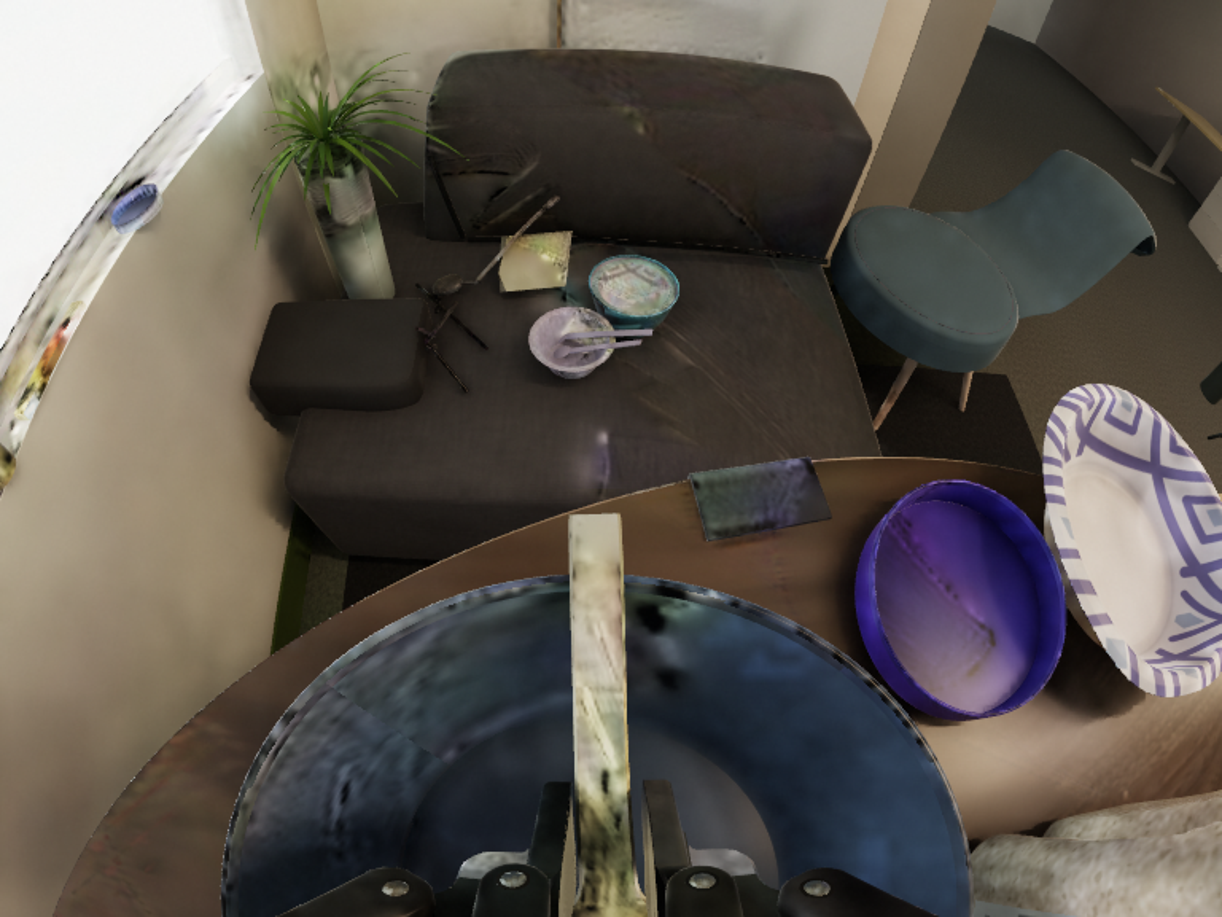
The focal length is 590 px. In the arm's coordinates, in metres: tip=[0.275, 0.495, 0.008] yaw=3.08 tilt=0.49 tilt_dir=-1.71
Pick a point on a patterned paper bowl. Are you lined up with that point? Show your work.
Patterned paper bowl: pixel (1151, 621)
Going straight down, the gripper lands at: (603, 806)
Offset right in the image ≈ 0.257 m
Offset up in the image ≈ 0.041 m
Image right, in the arm's axes = (cos(yaw), sin(yaw)) = (cos(3.08), sin(3.08)) = (-0.998, 0.062)
Image up, in the arm's axes = (-sin(yaw), cos(yaw)) = (-0.062, -0.998)
Move = offset right · image right + offset up · image up = 0.257 · (-0.998, 0.062) + 0.041 · (-0.062, -0.998) = (-0.259, -0.025) m
New position = tip + move = (0.275, 0.495) + (-0.259, -0.025) = (0.016, 0.470) m
Length of the move = √((-0.259)² + (-0.025)²) = 0.260 m
Lined up (within 0.02 m)? 0.260 ≥ 0.02, so no
